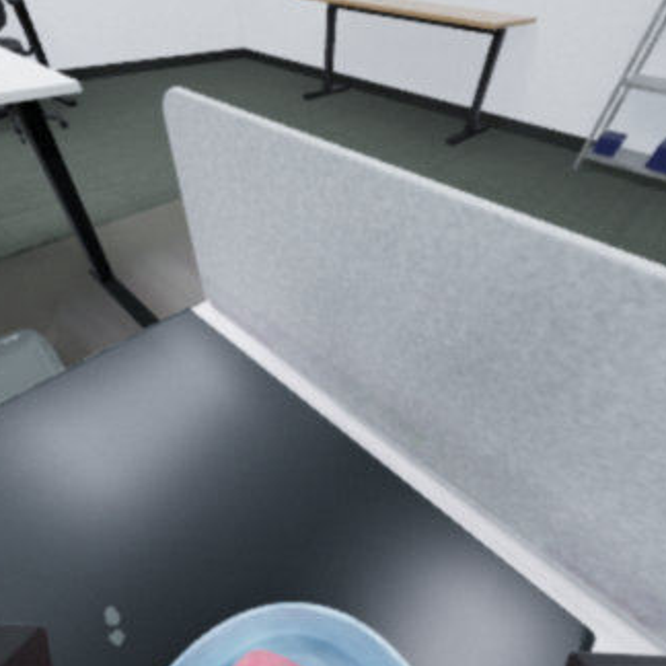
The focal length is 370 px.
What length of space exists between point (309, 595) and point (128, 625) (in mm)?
92

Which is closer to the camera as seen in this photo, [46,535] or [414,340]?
[46,535]

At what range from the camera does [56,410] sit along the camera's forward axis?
249mm

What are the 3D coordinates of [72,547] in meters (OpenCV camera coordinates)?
(-0.147, 0.122, 0.185)

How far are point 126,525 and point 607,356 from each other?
12.96 inches

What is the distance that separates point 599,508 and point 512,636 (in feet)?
0.66

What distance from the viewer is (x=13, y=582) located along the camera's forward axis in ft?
0.56

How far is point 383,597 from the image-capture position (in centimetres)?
18.3

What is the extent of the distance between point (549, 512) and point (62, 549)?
1.355 feet

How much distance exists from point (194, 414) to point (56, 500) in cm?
9.5

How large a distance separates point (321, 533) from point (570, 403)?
0.726ft

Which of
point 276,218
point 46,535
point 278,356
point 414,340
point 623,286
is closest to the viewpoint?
point 46,535

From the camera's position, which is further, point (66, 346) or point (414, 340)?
point (66, 346)

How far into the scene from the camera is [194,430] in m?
0.25

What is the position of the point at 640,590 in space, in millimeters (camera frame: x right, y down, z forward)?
(288, 246, 332)

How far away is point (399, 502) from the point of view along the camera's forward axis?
223 mm

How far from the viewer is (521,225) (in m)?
0.26

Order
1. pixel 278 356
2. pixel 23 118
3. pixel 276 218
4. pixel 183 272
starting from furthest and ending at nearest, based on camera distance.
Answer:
pixel 183 272 > pixel 23 118 > pixel 278 356 > pixel 276 218

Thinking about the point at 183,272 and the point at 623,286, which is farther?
the point at 183,272

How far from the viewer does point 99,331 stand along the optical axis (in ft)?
4.51

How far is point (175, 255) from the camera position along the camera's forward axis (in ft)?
5.86

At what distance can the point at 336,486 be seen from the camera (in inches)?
8.94

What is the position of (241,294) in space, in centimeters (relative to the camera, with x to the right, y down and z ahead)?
(-14.2, -5.0, 55.6)
